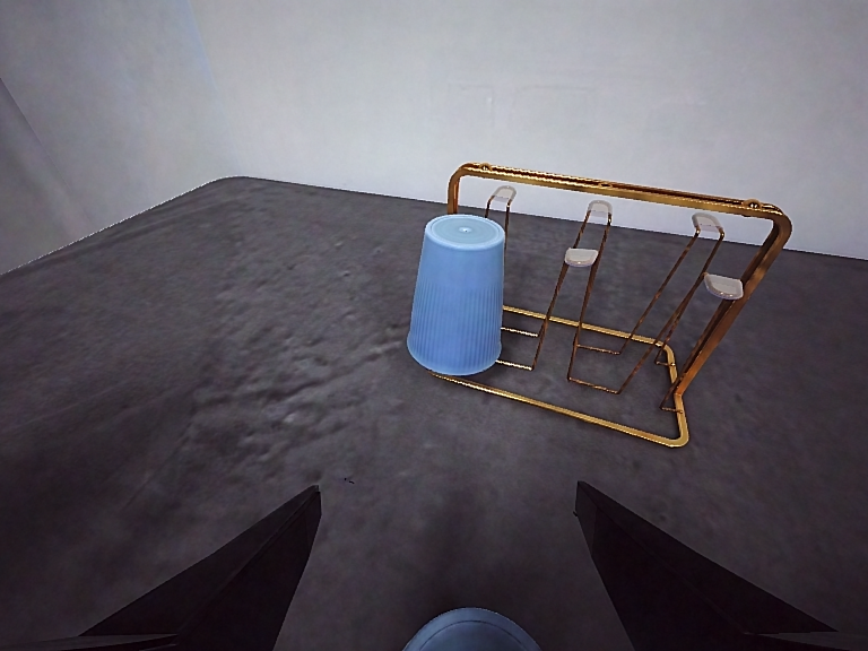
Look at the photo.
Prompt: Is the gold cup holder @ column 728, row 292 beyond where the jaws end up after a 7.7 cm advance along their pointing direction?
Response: Yes

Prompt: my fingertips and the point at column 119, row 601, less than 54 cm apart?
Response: Yes

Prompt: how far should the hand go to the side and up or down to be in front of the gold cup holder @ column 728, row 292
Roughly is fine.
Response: Right 17 cm and up 6 cm

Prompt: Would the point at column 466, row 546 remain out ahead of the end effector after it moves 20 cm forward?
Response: No

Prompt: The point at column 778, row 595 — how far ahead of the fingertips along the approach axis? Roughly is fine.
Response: About 8 cm

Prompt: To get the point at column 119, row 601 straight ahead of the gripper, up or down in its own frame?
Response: Down

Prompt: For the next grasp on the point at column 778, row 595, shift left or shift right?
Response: Right

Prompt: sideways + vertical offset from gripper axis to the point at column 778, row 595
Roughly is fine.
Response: Right 21 cm and down 13 cm

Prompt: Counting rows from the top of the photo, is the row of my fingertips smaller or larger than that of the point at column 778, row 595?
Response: Smaller

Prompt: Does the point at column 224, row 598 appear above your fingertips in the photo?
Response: No

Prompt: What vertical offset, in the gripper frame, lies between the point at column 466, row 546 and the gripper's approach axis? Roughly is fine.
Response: Down 11 cm

